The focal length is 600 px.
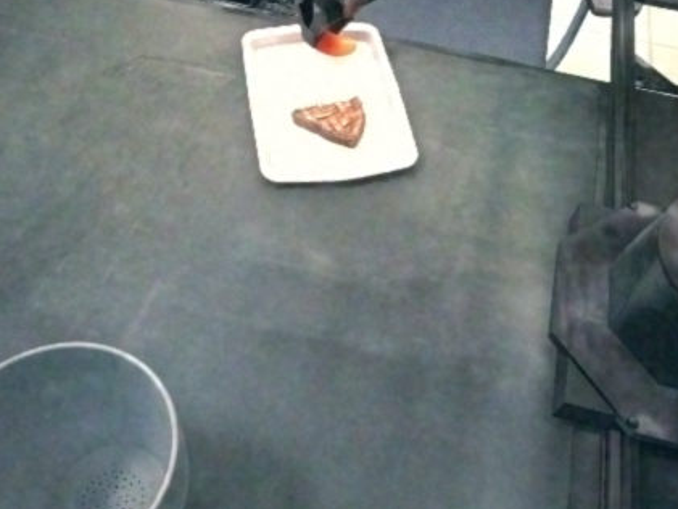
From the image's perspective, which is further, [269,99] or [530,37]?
[530,37]

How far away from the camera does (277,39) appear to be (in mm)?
661

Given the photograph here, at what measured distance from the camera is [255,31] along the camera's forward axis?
0.66 meters

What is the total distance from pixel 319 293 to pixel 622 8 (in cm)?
51.2

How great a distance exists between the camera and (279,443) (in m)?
0.42

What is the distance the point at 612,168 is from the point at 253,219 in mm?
338

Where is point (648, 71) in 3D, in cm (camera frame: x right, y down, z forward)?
(34.2, -20.1, 66.4)

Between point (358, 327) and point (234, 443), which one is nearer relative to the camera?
point (234, 443)

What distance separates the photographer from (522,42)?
1.21 metres

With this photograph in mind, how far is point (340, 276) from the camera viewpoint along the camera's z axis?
0.50 metres

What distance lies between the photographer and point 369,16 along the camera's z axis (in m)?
1.24

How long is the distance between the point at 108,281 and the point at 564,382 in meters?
0.36

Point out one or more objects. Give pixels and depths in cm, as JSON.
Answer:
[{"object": "grey cup", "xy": [24, 503], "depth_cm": 36.8}, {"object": "brown triangular wedge", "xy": [330, 120], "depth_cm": 57.7}]

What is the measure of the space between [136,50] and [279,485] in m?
0.48

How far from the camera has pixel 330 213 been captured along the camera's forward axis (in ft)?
1.76

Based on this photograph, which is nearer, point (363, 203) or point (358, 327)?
point (358, 327)

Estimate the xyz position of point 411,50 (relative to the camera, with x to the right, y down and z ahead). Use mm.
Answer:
(80, -222, 668)

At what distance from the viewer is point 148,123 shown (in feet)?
1.94
